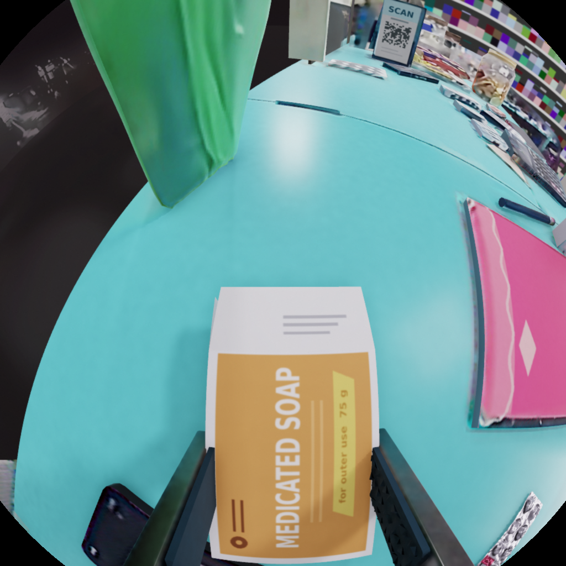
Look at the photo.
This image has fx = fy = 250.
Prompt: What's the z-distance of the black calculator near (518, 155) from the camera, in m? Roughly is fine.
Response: Somewhere near 0.22 m.

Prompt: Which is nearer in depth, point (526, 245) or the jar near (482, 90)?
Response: The nearer one is point (526, 245).

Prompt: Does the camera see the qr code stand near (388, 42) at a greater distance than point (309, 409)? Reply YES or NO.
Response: YES

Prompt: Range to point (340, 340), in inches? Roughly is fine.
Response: Point (340, 340) sits about 3 in away.

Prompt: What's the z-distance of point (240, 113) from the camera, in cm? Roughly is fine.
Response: 14 cm, roughly.

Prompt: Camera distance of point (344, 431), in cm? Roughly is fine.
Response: Estimated at 7 cm.

